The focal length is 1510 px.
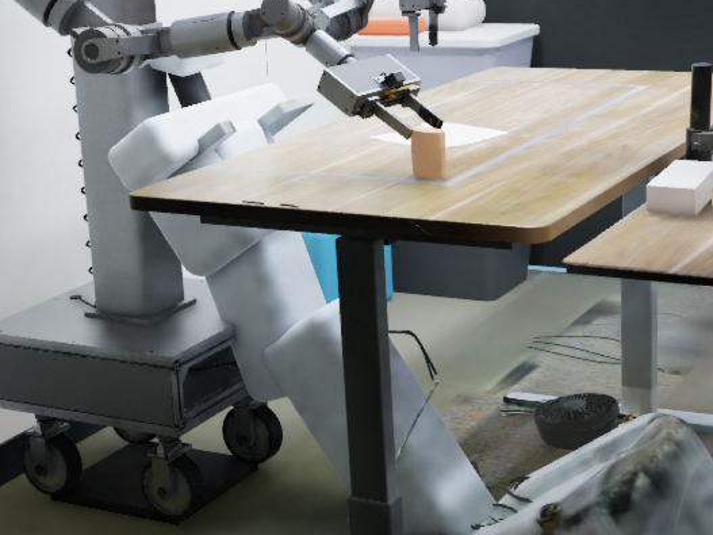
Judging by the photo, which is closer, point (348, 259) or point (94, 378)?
point (348, 259)

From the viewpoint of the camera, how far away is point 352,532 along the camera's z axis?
2459 millimetres

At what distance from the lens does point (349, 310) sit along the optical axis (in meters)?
2.36

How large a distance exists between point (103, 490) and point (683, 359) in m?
1.68

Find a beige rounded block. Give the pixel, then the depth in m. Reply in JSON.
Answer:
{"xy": [432, 161], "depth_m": 2.476}

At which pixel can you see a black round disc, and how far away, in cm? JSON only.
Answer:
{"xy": [562, 431], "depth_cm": 356.7}

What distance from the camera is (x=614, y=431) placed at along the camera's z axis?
10.706 feet

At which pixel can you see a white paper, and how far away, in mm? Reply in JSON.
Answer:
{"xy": [456, 138], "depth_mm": 2810}

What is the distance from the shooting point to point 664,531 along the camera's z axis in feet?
9.38

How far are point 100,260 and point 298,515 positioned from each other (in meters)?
0.71

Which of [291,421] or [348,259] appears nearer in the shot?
[348,259]

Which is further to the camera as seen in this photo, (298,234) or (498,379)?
(498,379)

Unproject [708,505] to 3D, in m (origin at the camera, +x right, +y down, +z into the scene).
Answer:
(0.683, 0.462, 2.945)

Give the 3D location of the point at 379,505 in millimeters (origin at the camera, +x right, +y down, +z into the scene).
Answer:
(37, 381, 2420)

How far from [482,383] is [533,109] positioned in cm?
115.3

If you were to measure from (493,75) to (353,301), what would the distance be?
4.541 ft

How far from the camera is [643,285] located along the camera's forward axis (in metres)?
3.62

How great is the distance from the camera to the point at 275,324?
126.57 inches

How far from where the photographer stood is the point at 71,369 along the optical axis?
10.480 feet

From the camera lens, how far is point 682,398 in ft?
12.74

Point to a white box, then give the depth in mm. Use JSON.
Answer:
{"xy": [689, 190], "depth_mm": 2332}
